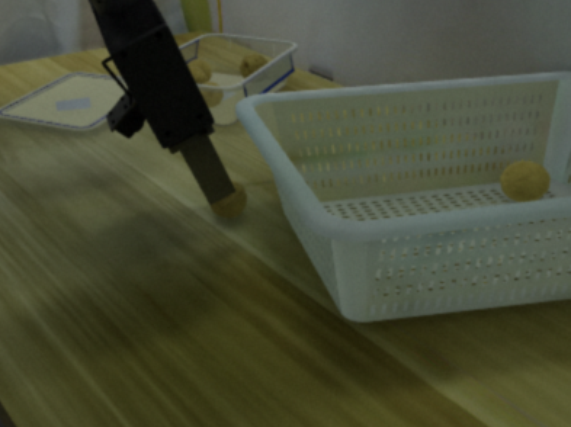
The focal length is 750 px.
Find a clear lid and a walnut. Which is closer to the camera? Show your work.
Clear lid: at (79, 102), depth ~ 95.1 cm
Walnut: at (515, 177), depth ~ 69.2 cm
Depths: 69.2 < 95.1
Closer to the camera: walnut
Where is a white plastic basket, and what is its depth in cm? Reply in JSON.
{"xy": [368, 241], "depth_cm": 49.6}
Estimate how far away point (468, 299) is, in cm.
57.4
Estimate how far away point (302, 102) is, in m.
0.690
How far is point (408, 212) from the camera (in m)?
0.696
